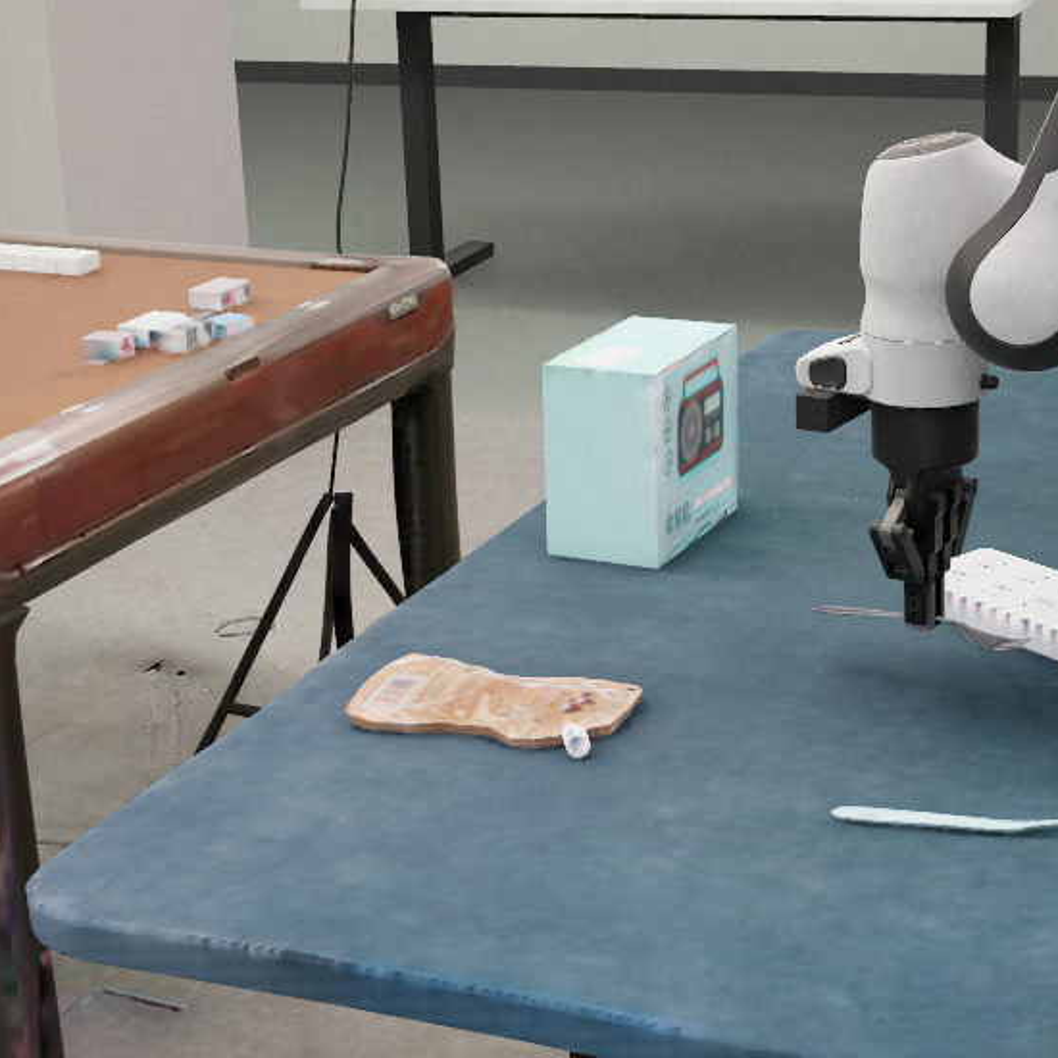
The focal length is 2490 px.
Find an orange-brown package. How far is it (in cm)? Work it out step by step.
Position in the image: (481, 693)
Edge pixels: (359, 688), (624, 718)
Apparent size = √((624 - 359)² + (718 - 688)²) = 267 px
True size ≈ 19.6 cm
Distance from the camera = focal length × true size / apparent size = 2490 × 19.6 / 267 = 182.8 cm
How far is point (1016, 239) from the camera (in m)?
1.555
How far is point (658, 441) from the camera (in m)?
2.027
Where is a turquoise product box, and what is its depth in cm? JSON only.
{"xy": [651, 397], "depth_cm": 201.4}
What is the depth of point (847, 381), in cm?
172.7
